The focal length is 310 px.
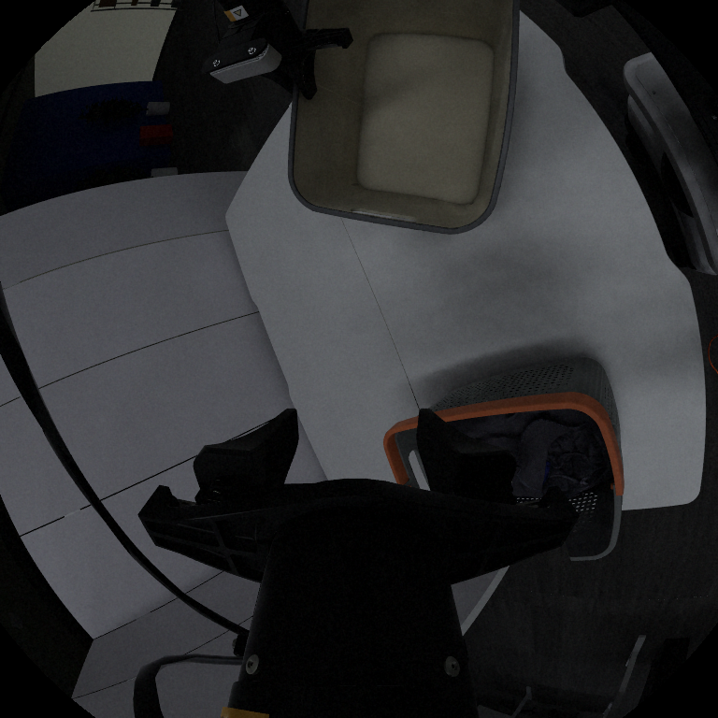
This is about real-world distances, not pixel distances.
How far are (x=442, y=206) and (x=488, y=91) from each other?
233mm

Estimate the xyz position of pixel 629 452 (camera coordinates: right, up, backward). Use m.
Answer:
(0.469, -0.161, -0.368)

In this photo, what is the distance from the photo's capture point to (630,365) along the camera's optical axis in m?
0.34

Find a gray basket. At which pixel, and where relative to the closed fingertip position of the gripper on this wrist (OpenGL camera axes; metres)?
(471, 399), offset (0.173, -0.023, -0.271)

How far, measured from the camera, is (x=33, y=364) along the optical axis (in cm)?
58.5

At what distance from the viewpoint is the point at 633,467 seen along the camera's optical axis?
365 mm

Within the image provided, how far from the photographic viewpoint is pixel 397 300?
25.36 inches

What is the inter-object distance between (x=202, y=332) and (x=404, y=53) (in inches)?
40.18

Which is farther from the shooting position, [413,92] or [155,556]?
[155,556]

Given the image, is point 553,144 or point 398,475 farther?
point 398,475

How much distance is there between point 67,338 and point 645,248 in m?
1.42

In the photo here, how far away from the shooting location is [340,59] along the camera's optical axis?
0.30 metres

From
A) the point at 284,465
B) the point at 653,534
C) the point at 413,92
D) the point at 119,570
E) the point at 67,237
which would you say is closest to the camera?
the point at 284,465

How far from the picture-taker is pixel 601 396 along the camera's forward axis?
300mm

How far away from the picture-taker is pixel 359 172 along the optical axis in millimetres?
484

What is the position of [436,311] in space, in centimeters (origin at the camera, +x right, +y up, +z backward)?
(15.2, 9.3, -58.6)

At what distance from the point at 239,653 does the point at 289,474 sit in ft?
3.71

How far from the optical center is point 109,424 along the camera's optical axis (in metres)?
0.73
